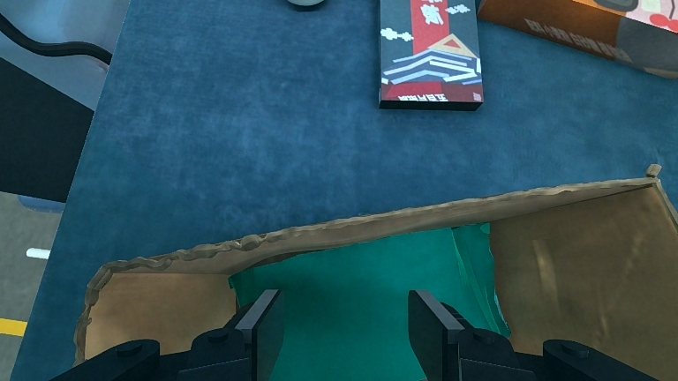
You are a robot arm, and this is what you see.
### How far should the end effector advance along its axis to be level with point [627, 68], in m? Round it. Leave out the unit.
0.18

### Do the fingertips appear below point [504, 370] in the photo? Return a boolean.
false

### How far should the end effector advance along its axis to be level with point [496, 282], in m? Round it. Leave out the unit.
0.13

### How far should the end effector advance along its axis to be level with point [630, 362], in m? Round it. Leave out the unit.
0.02

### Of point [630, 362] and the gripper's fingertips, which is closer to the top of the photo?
the gripper's fingertips

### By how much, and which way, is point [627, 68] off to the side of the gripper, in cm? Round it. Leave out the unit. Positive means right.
+29

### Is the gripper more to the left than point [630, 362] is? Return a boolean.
true

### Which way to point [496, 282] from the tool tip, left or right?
right

